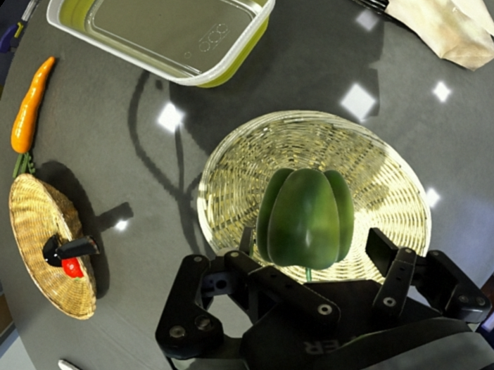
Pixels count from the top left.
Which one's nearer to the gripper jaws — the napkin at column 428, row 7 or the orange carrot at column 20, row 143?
The napkin.
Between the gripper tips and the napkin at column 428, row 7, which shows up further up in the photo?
The napkin at column 428, row 7.
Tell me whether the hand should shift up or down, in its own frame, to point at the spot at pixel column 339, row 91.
Up.
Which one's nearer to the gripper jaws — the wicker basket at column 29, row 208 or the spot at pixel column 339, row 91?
The spot at pixel column 339, row 91.
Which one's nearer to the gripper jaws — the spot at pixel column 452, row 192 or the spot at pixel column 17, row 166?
The spot at pixel column 452, row 192.
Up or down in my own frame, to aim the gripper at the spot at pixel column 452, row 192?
Up.
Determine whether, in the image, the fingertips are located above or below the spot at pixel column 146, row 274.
Above.
